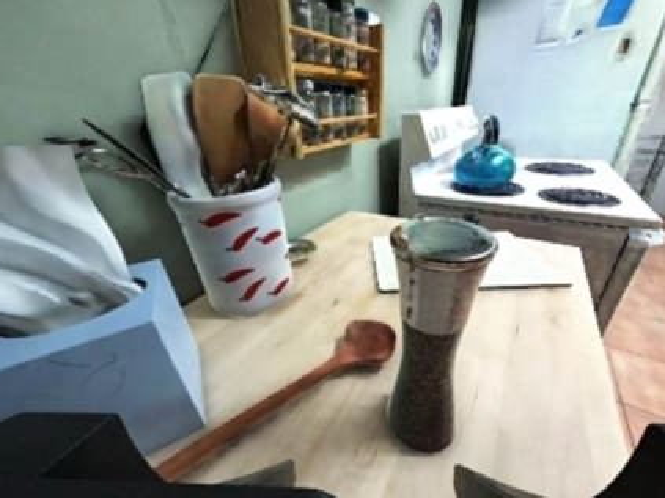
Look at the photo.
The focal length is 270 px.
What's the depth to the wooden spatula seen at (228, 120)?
Relative to the camera, the wooden spatula seen at (228, 120) sits at a depth of 367 millimetres.
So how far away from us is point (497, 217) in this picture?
Seen from the camera, point (497, 217) lies at a depth of 748 millimetres.
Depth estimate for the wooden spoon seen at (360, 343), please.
Relative to the camera, the wooden spoon seen at (360, 343) sits at a depth of 326 millimetres.
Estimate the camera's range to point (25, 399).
The picture puts point (25, 399) at a depth of 192 millimetres.
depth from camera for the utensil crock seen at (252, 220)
The camera sees the utensil crock seen at (252, 220) at a depth of 350 millimetres.
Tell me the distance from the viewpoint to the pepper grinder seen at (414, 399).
From where the picture was taken, the pepper grinder seen at (414, 399) is about 211 millimetres away.
